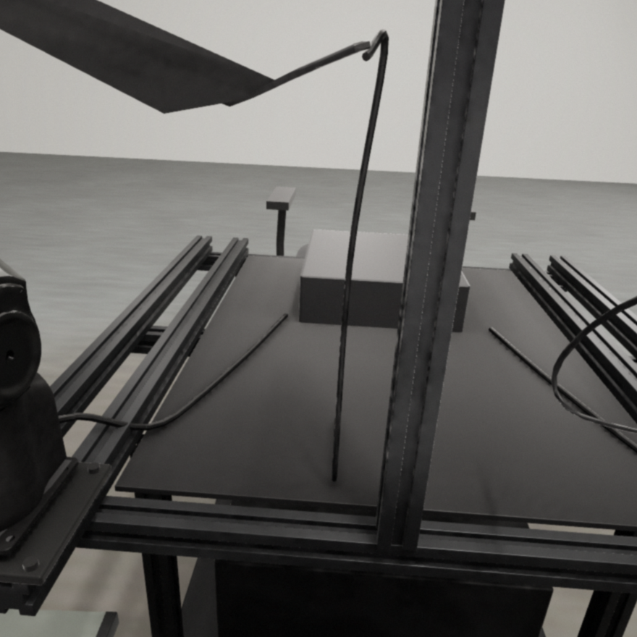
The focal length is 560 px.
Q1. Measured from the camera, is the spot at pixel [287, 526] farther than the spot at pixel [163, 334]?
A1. no

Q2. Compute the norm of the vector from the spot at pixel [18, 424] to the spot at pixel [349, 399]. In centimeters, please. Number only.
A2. 33.9

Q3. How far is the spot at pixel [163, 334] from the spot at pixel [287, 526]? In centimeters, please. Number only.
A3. 32.2

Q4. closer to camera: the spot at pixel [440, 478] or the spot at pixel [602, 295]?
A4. spot at pixel [440, 478]

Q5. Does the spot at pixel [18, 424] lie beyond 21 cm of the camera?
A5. yes

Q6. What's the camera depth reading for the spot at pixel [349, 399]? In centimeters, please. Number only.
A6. 60.4

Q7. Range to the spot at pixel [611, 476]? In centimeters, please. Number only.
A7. 50.3

